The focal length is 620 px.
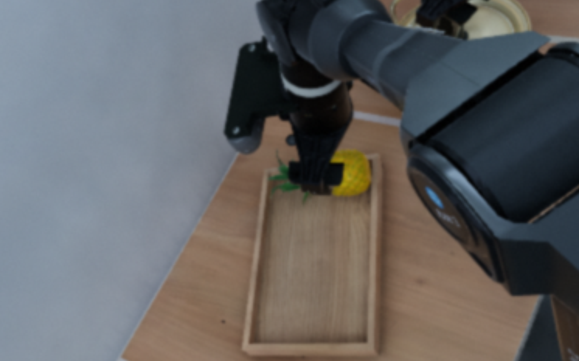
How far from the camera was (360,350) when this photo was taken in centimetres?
68.7

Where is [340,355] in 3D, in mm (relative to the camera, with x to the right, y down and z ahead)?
(58, 202, 710)

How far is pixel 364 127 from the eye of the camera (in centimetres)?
87.4

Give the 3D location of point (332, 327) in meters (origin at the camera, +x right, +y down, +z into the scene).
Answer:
(0.050, 0.172, 0.723)

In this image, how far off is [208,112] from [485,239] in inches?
23.67

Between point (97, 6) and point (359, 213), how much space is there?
393 millimetres

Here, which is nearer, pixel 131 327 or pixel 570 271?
pixel 570 271

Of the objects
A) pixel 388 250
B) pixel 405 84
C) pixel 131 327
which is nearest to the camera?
pixel 405 84

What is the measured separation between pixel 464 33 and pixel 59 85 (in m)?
0.490

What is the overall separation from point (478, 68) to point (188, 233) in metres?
0.617

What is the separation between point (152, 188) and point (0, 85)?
0.262 metres

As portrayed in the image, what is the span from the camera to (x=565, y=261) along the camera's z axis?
11.28 inches

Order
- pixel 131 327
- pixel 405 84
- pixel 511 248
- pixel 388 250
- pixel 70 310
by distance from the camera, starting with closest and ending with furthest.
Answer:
1. pixel 511 248
2. pixel 405 84
3. pixel 70 310
4. pixel 388 250
5. pixel 131 327

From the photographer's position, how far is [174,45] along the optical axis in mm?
746

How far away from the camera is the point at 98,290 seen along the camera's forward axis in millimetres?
741

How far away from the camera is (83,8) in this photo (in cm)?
61.2

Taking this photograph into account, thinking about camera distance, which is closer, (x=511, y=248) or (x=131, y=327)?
(x=511, y=248)

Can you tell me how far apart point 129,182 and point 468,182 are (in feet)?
1.738

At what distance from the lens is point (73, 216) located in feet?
2.208

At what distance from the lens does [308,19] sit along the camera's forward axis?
443mm

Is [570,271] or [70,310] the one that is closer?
[570,271]

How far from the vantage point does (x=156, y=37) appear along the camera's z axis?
0.715m

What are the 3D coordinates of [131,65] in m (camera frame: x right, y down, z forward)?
(-0.177, -0.128, 0.691)
